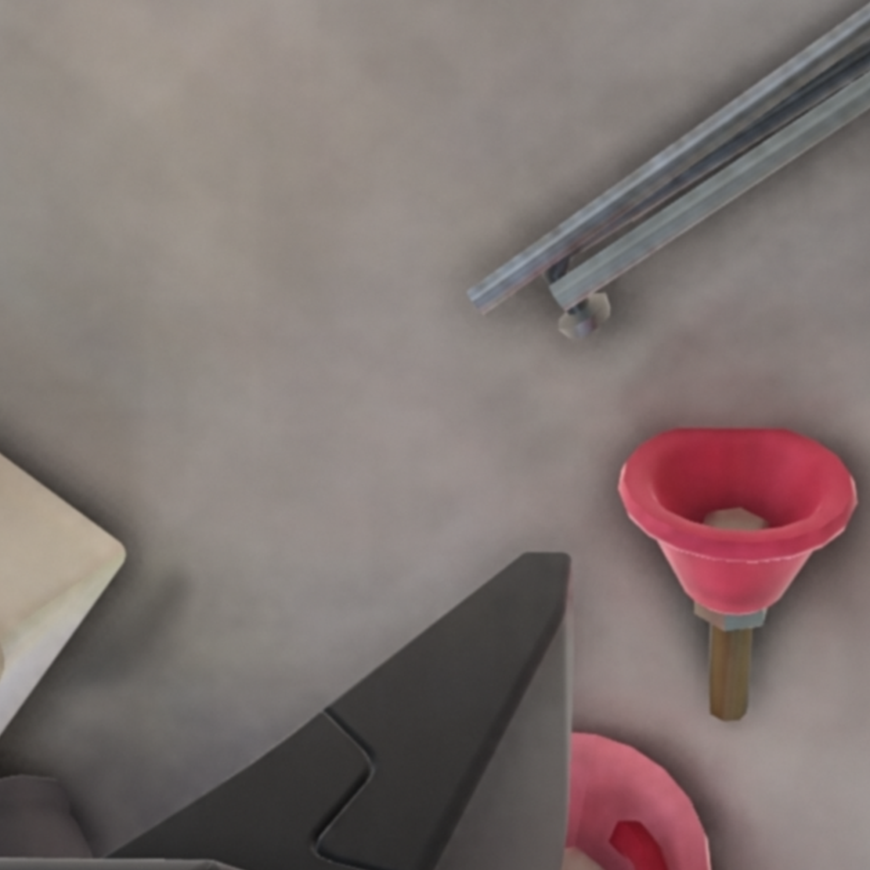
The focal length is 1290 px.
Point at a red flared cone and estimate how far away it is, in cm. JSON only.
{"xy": [701, 500], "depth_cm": 13.4}
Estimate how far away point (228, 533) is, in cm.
13.7
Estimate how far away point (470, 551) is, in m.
0.137
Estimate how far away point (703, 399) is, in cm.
13.6
